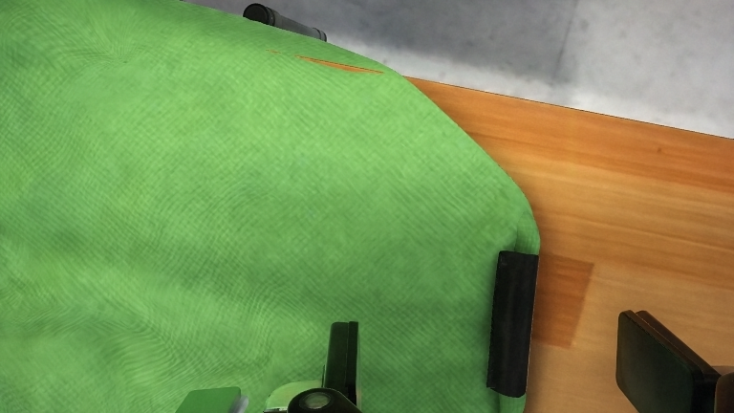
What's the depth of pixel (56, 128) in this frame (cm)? Roughly 19.9 centimetres.
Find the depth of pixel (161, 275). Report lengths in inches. It's 7.9 inches away.
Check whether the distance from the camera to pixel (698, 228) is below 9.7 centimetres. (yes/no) No.
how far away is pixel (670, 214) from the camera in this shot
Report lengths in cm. Close to 19.0 centimetres.
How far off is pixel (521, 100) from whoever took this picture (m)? Somewhere near 0.186 metres.
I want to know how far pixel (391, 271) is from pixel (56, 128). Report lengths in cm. They're about 12.0 centimetres apart.
